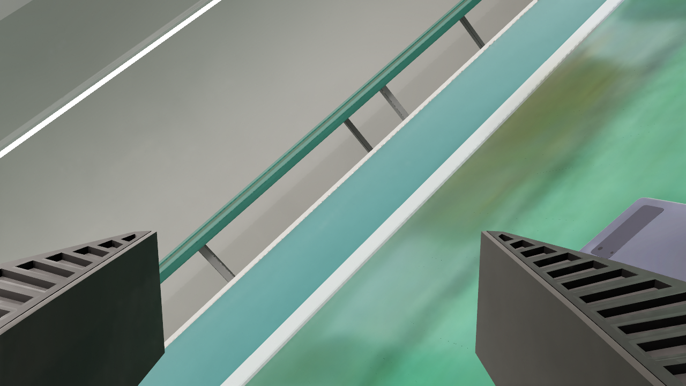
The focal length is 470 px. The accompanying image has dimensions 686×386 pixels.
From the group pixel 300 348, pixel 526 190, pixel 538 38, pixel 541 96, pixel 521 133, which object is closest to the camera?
pixel 526 190

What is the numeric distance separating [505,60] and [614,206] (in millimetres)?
548

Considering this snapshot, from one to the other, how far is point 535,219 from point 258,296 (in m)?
0.403

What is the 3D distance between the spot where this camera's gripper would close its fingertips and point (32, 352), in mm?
58

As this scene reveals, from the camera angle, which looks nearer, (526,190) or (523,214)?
(523,214)

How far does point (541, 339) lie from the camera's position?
69 mm

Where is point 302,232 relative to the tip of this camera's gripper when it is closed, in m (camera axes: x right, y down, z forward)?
(-0.060, 0.043, 0.632)

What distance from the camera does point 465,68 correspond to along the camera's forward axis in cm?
94.0

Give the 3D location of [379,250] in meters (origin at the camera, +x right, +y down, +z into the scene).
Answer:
(0.034, 0.054, 0.440)

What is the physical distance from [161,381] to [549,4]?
899mm

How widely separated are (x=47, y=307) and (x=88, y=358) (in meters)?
0.014

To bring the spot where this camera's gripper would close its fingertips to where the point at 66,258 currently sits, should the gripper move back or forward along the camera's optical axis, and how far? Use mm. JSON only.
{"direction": "back", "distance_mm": 24}

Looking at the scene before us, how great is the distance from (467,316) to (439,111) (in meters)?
0.558

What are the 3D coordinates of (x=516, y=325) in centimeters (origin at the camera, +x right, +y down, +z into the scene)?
(2.9, 2.2, 7.8)

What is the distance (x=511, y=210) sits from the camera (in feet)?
1.065

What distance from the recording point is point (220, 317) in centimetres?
65.7

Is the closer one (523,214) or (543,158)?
(523,214)

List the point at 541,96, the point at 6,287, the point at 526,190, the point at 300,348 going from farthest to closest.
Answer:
the point at 541,96
the point at 300,348
the point at 526,190
the point at 6,287

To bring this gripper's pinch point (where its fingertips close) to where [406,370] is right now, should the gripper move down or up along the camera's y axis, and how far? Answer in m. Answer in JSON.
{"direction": "down", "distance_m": 0.077}

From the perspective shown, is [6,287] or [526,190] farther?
[526,190]

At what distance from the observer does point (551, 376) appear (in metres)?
0.065

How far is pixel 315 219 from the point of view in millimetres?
752

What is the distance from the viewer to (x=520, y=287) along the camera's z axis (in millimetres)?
76

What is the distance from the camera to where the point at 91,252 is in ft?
0.282

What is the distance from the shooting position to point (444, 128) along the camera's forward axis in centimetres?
64.9

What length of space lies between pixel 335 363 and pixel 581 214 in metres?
0.183

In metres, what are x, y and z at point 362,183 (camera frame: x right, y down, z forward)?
(0.030, -0.015, 0.729)
